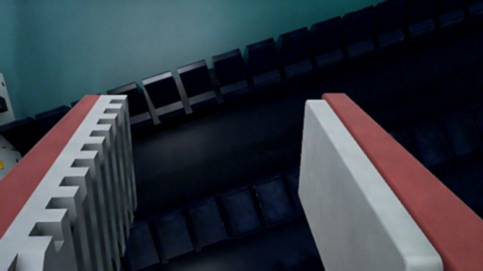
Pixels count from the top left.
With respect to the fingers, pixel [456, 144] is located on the right.
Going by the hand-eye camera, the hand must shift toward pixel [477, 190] down.
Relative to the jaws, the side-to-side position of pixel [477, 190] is 13.0 cm right.
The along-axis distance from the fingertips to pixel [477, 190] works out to 11.5 cm.
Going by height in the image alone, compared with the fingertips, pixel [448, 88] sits higher.
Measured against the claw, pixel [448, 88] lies right.
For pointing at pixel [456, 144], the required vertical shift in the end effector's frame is down.
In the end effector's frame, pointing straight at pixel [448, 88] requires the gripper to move down.
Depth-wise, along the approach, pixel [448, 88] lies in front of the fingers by 14.3 cm.
